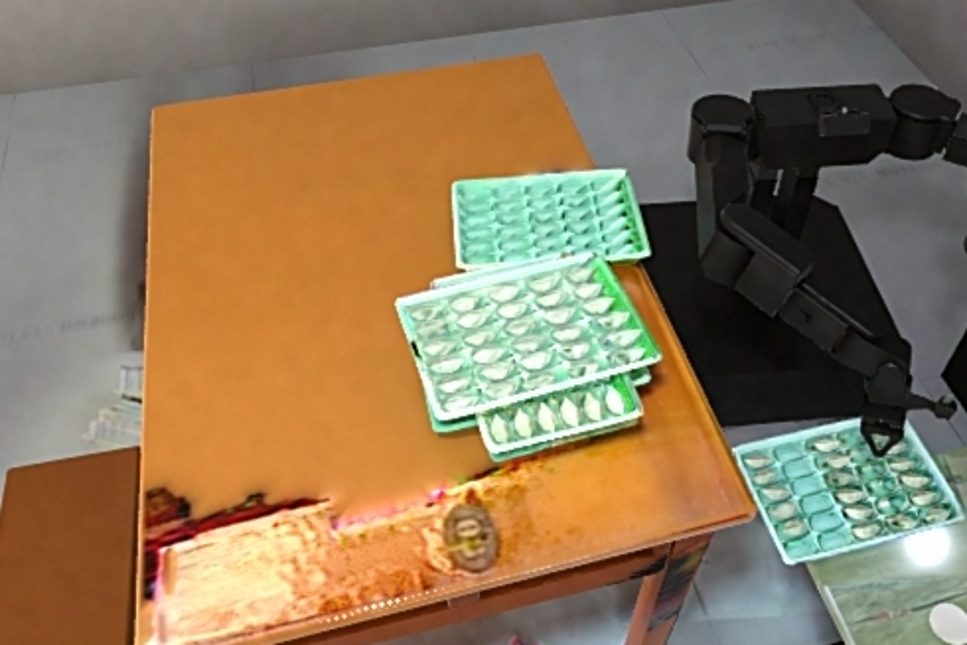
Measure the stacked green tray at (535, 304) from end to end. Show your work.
Real span ≈ 33.2 cm
Edges: (416, 360), (631, 302)
Span in the image = √((631 − 416)² + (360 − 302)²) = 223 px
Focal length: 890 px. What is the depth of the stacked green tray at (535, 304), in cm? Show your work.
Depth = focal length × real span / span in the image = 890 × 33.2 / 223 = 132.5 cm
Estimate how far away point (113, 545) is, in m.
1.535
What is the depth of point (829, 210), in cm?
242.8
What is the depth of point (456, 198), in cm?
162.5
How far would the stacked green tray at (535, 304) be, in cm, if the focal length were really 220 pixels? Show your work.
Depth = focal length × real span / span in the image = 220 × 33.2 / 223 = 32.8 cm
